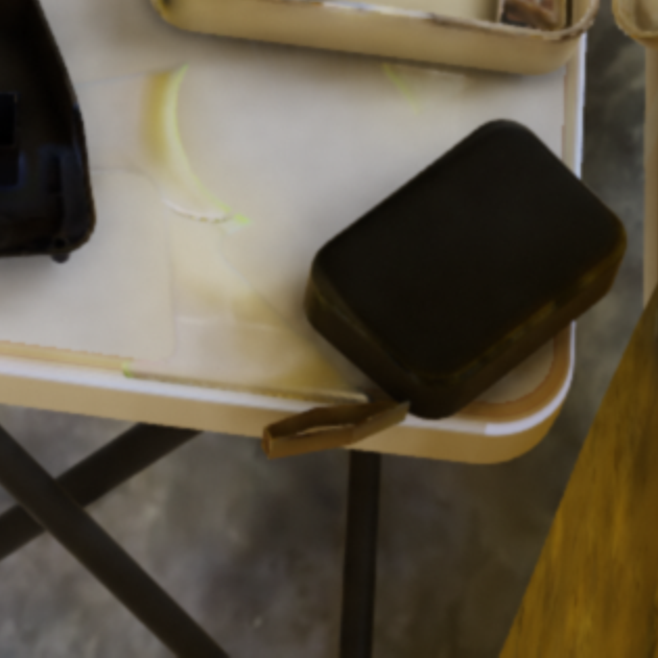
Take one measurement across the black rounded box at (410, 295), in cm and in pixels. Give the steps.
Real span ≈ 8.6 cm
Endpoints: (353, 221), (484, 390)
Span in the image = √((484 - 353)² + (390 - 221)²) = 214 px
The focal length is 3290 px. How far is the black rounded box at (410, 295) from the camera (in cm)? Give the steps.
Depth = focal length × real span / span in the image = 3290 × 8.6 / 214 = 132.2 cm
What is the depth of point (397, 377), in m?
1.308
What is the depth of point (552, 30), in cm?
140.3
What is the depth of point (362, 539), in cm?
212.4
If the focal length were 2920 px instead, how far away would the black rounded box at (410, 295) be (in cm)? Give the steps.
Depth = focal length × real span / span in the image = 2920 × 8.6 / 214 = 117.3 cm
